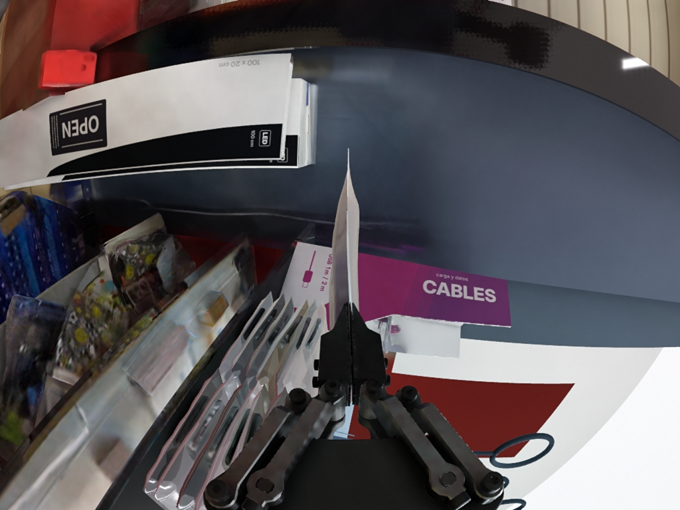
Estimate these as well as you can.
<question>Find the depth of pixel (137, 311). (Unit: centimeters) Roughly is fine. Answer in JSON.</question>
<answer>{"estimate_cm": 72}</answer>
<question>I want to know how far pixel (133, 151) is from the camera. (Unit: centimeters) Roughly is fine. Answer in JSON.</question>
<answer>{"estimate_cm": 54}</answer>
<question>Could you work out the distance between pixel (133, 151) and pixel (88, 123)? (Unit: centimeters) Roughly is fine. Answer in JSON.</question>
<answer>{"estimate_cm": 16}</answer>
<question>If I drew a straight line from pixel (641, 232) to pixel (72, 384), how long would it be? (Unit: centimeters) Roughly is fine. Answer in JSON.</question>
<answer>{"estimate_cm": 160}</answer>
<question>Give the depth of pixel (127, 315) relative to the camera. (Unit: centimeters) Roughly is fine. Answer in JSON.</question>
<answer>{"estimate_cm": 73}</answer>
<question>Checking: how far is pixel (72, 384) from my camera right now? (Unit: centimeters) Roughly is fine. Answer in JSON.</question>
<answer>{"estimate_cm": 48}</answer>
